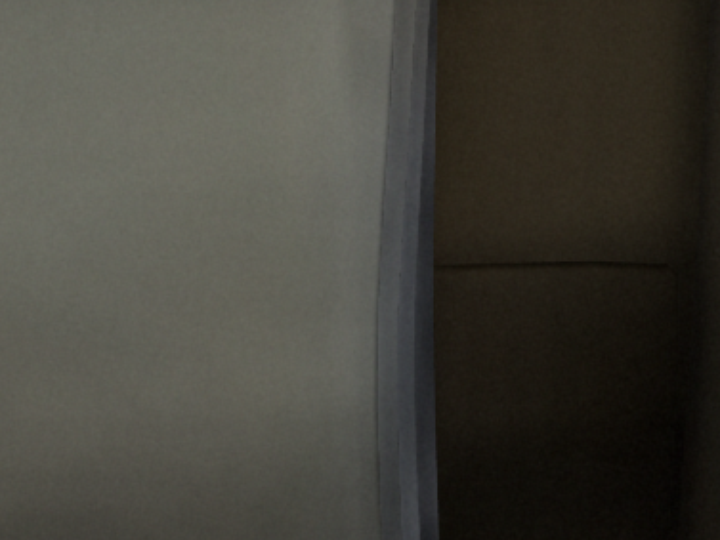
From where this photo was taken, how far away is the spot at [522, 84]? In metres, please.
Roughly 0.255 m.
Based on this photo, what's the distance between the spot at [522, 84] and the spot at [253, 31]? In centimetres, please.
Around 8.4 cm.
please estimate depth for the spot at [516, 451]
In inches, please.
Roughly 10.4 in from the viewpoint.
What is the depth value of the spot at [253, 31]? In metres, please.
I'd say 0.176 m.
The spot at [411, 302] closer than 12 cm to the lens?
No.
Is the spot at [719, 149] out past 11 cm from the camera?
Yes.
